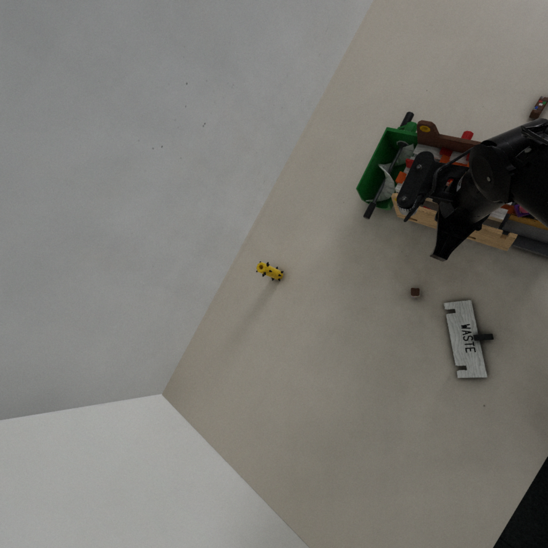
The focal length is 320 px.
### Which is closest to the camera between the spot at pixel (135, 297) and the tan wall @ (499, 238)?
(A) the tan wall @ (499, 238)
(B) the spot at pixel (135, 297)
(A) the tan wall @ (499, 238)

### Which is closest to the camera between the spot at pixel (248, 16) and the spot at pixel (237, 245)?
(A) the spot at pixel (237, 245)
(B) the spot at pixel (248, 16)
(B) the spot at pixel (248, 16)

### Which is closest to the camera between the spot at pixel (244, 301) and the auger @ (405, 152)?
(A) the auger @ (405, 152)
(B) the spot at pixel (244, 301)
(A) the auger @ (405, 152)

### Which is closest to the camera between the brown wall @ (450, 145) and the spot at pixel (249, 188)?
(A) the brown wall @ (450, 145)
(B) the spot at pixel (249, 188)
(A) the brown wall @ (450, 145)

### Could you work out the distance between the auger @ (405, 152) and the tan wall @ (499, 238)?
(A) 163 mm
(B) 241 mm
(B) 241 mm

